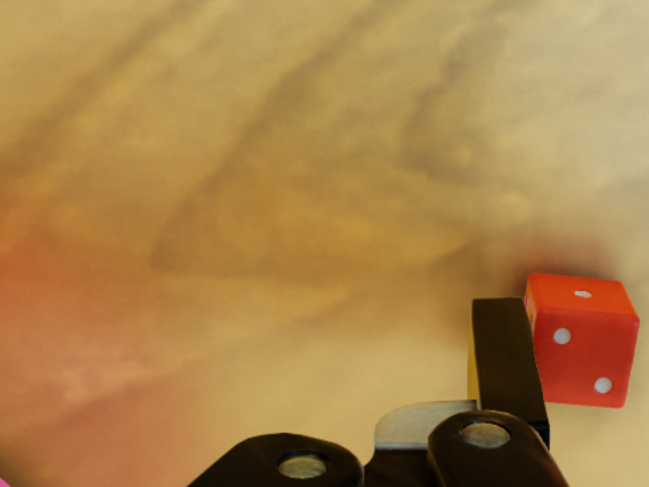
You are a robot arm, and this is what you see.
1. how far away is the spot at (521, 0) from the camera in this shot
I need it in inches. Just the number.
6.9
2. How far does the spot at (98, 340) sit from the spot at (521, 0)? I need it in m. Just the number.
0.083
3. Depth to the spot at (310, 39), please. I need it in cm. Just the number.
17.8
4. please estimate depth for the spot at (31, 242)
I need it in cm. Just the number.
19.1
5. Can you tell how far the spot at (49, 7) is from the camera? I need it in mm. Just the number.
178
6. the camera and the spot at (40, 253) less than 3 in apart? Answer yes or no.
No
